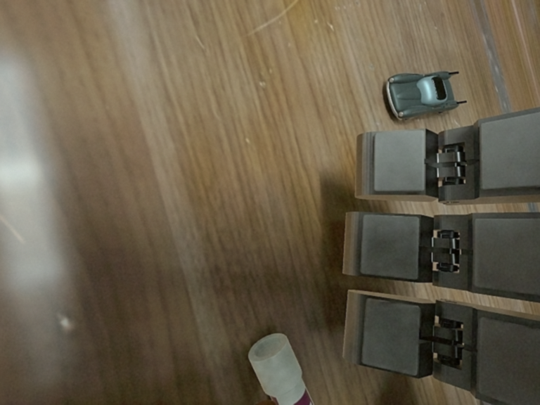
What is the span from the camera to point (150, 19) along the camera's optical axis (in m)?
0.143

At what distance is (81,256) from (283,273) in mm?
89

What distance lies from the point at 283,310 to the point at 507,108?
1.080 feet

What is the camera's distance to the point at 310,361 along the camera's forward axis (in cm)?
16.5

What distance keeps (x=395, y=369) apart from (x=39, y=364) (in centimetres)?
12.8

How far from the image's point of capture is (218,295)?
0.143 m

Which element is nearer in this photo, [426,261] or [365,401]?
[426,261]

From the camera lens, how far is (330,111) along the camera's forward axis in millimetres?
195

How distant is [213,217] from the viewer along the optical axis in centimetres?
14.7

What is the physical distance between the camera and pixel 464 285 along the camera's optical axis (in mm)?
132

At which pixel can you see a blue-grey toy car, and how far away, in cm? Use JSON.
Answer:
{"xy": [406, 90], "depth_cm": 22.2}

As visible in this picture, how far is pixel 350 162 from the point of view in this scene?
0.653 ft

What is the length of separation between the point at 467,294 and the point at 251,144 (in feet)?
0.686

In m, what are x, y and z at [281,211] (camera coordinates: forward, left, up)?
(0.167, -0.006, -0.005)

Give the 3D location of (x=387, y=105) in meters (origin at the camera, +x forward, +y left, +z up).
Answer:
(0.226, -0.082, 0.068)

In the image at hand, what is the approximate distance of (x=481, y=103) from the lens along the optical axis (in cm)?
30.3

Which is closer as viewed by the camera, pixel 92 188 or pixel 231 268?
pixel 92 188

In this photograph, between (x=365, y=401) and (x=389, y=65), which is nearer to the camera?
(x=365, y=401)
